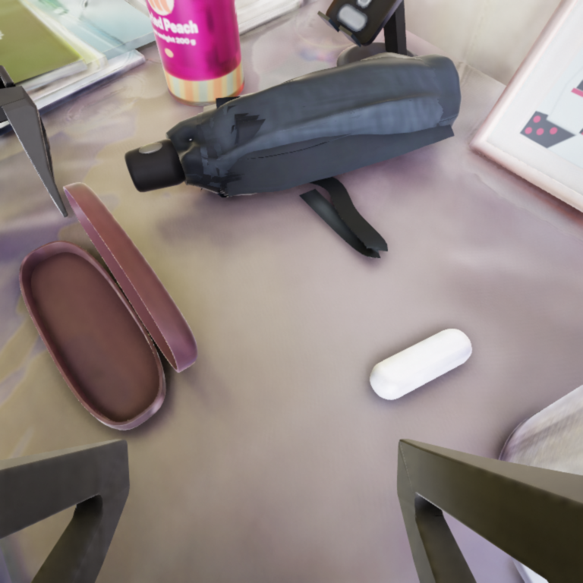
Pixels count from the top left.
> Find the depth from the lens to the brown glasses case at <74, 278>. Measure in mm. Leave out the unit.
306
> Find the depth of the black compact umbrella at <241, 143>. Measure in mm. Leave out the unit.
308
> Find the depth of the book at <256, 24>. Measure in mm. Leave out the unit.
506
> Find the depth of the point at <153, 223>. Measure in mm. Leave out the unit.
341
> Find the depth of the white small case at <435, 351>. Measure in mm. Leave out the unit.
259
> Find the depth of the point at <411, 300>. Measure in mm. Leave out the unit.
300
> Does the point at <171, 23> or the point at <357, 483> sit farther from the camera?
point at <171, 23>
